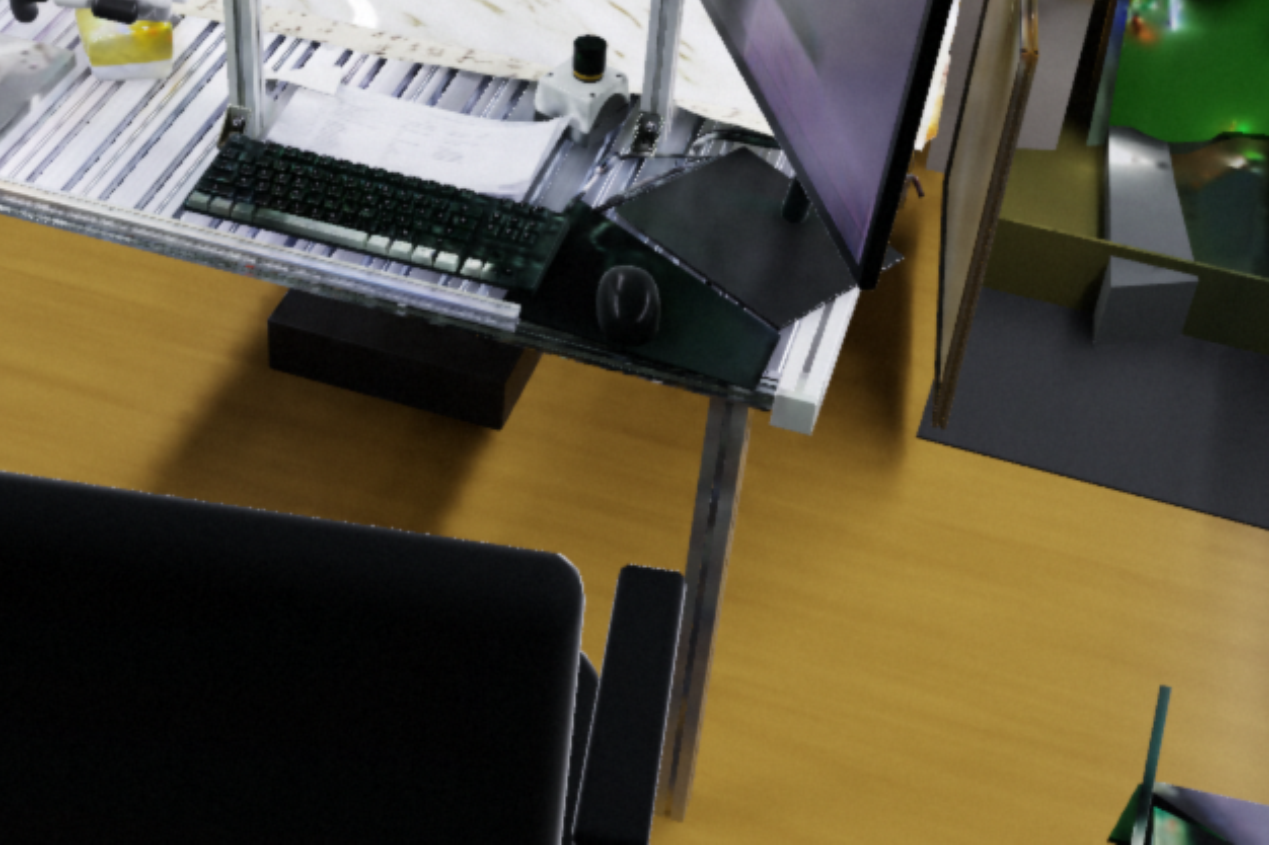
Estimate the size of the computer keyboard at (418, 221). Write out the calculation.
Physical size ≈ 36.4 cm
Edge pixels: (206, 170), (555, 255)
Size in the image = √((555 − 206)² + (255 − 170)²) = 359 px
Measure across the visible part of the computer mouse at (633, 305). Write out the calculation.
Physical size ≈ 6.1 cm
Edge pixels: (596, 305), (660, 305)
Size in the image = 660 − 596 = 64 px
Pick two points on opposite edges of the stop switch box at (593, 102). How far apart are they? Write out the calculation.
Physical size ≈ 9.3 cm
Edge pixels: (555, 68), (619, 125)
Size in the image = √((619 − 555)² + (125 − 68)²) = 86 px
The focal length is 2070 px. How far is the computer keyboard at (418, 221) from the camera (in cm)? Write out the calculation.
Depth = focal length × physical size / size in the image = 2070 × 36.4 / 359 = 209.9 cm
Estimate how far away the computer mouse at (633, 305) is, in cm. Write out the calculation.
Depth = focal length × physical size / size in the image = 2070 × 6.1 / 64 = 197.3 cm
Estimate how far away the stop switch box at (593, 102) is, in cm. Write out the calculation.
Depth = focal length × physical size / size in the image = 2070 × 9.3 / 86 = 223.8 cm
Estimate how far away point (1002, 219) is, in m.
3.21
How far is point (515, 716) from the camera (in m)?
1.29
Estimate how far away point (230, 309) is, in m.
3.10
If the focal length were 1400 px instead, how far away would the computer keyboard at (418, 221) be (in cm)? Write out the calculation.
Depth = focal length × physical size / size in the image = 1400 × 36.4 / 359 = 141.9 cm
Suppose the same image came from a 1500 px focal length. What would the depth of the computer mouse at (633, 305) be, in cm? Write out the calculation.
Depth = focal length × physical size / size in the image = 1500 × 6.1 / 64 = 143.0 cm
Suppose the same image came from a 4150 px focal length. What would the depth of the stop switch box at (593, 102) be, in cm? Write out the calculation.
Depth = focal length × physical size / size in the image = 4150 × 9.3 / 86 = 448.8 cm
